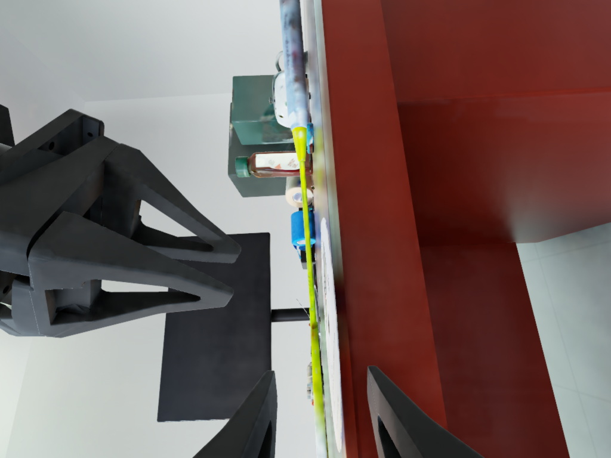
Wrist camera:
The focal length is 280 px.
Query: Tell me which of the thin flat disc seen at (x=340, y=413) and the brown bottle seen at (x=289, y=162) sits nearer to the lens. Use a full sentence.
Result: Looking at the thin flat disc seen at (x=340, y=413) and the brown bottle seen at (x=289, y=162), what sits nearer the lens is the thin flat disc.
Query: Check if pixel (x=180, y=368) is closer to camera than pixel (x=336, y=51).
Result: No.
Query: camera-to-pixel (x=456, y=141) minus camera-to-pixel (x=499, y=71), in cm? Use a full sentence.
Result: Pixel (x=456, y=141) sits deeper in the scene than pixel (x=499, y=71), by 6.1 cm.
